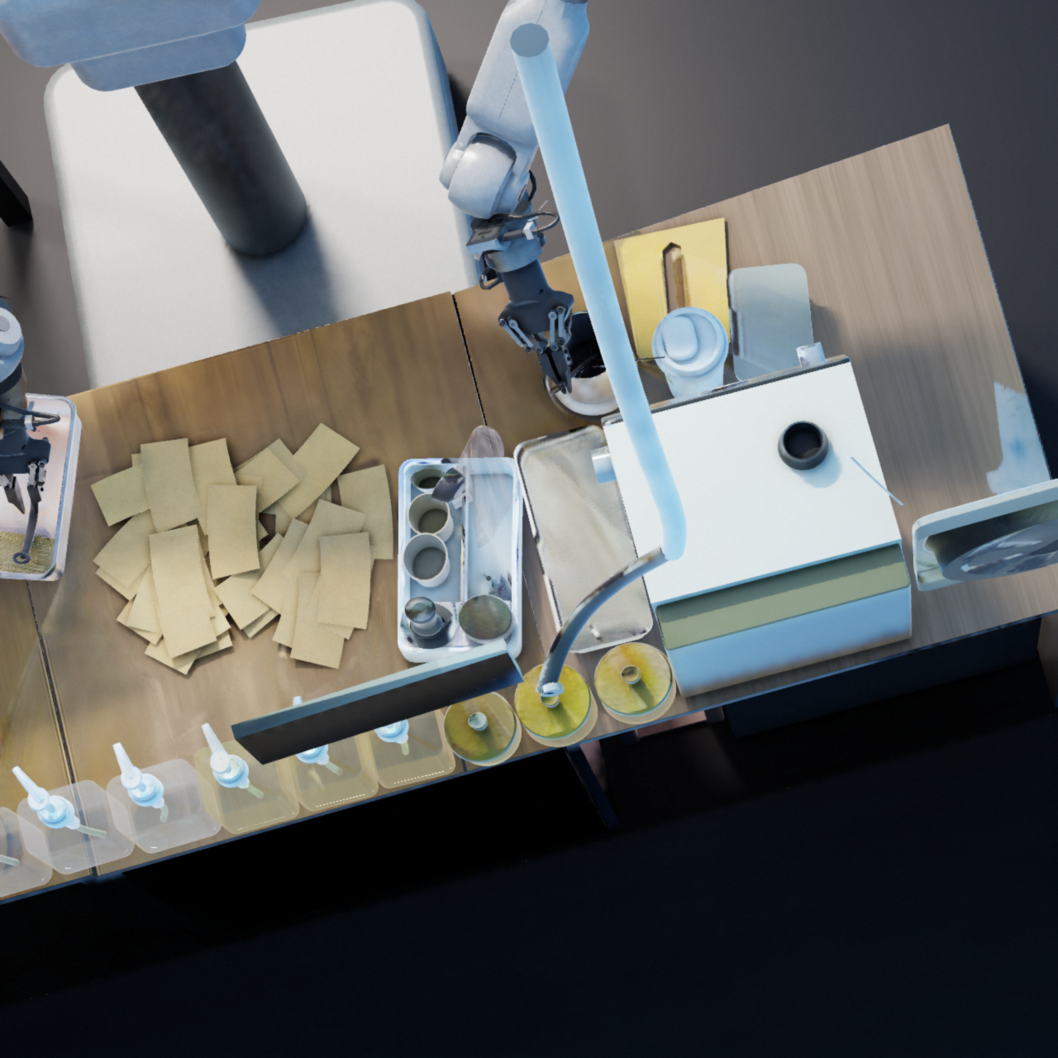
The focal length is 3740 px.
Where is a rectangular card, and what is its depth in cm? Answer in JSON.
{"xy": [169, 493], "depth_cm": 468.0}
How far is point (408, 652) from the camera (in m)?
4.559
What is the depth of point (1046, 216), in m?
5.435
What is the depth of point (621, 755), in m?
5.320
